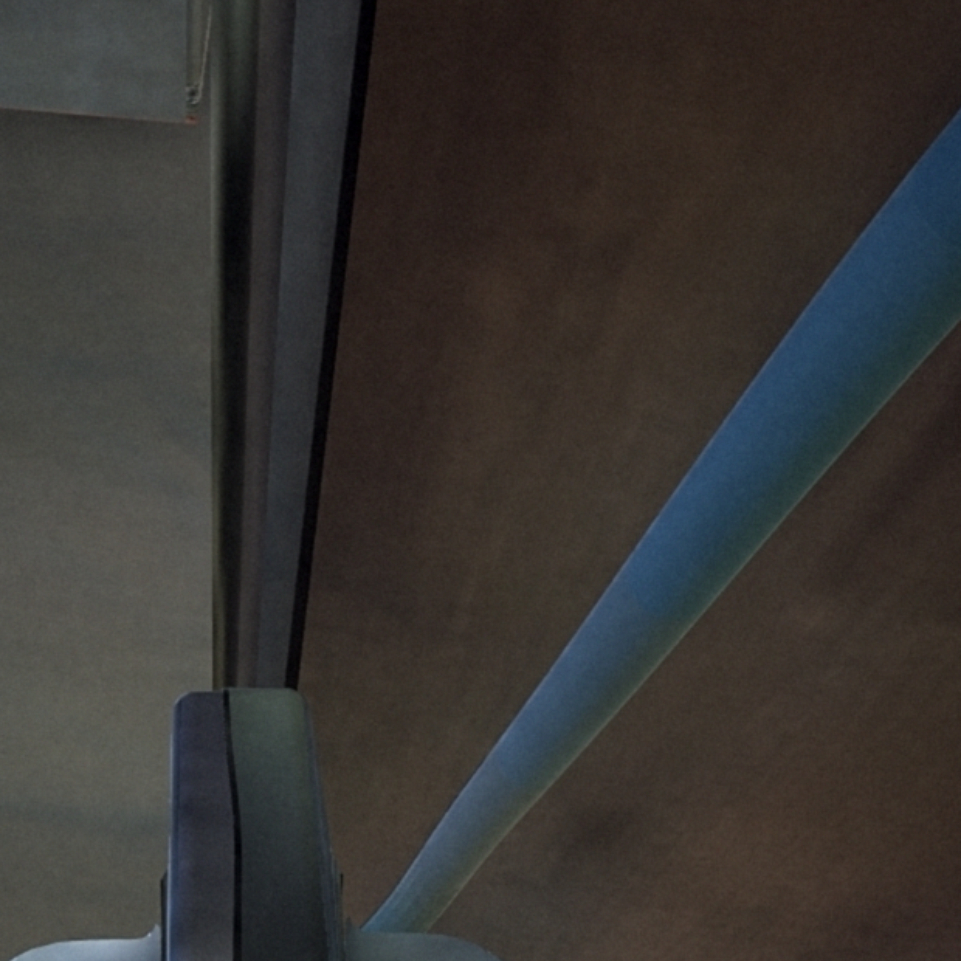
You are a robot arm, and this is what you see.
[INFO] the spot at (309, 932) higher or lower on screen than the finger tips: lower
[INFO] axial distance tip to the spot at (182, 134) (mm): 32
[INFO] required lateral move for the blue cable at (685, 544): right
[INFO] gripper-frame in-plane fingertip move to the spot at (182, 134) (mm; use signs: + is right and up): -6, 45
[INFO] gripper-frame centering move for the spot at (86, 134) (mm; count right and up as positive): -14, 44
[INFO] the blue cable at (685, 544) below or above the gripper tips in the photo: above
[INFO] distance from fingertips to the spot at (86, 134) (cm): 5.8
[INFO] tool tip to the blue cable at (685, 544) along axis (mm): 18
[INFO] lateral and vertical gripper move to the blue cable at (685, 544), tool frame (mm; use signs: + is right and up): 38, 12
